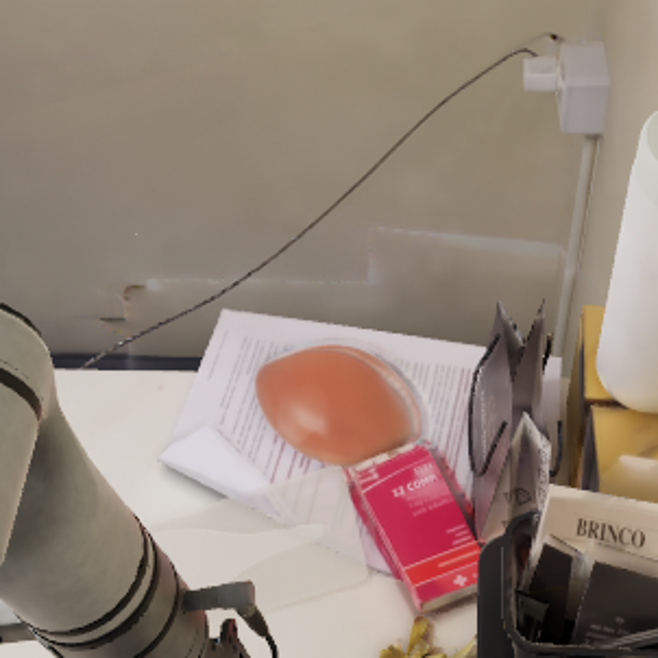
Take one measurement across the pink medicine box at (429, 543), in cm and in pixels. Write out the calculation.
Real size ≈ 12.7 cm
Edge pixels: (381, 454), (459, 598)
Apparent size = √((459 - 381)² + (598 - 454)²) = 164 px
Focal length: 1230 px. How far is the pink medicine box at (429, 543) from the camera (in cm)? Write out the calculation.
Depth = focal length × real size / apparent size = 1230 × 12.7 / 164 = 95.2 cm
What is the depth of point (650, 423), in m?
0.814
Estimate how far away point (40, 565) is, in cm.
42.7
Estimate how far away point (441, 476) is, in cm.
92.3
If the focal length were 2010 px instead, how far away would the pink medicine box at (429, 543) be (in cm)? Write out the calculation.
Depth = focal length × real size / apparent size = 2010 × 12.7 / 164 = 155.7 cm
